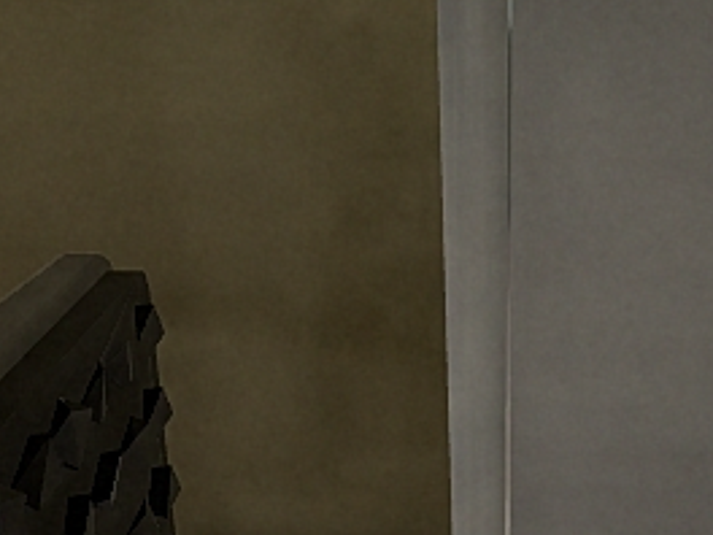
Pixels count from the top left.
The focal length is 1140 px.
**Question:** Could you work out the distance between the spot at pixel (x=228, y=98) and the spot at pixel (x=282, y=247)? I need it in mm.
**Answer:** 20 mm

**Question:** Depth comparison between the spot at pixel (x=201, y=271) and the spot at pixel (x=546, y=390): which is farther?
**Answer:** the spot at pixel (x=201, y=271)

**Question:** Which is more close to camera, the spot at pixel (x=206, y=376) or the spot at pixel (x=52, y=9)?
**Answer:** the spot at pixel (x=52, y=9)

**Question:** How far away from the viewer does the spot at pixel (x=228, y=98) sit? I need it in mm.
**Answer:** 137 mm

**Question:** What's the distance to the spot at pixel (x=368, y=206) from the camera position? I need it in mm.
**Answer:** 142 mm

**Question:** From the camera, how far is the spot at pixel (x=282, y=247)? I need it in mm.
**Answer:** 146 mm

